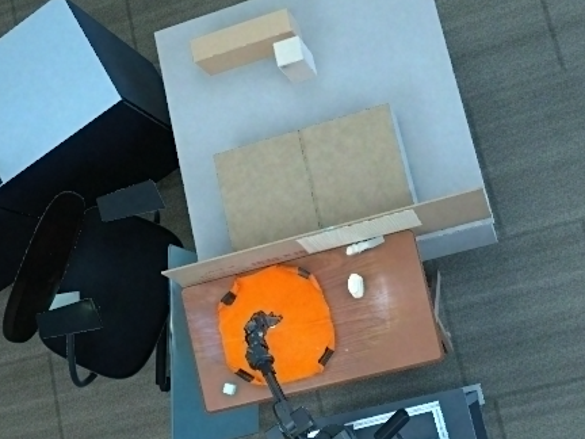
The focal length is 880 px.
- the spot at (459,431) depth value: 2.24 metres.
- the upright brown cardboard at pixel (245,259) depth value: 2.29 metres.
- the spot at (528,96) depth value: 3.02 metres.
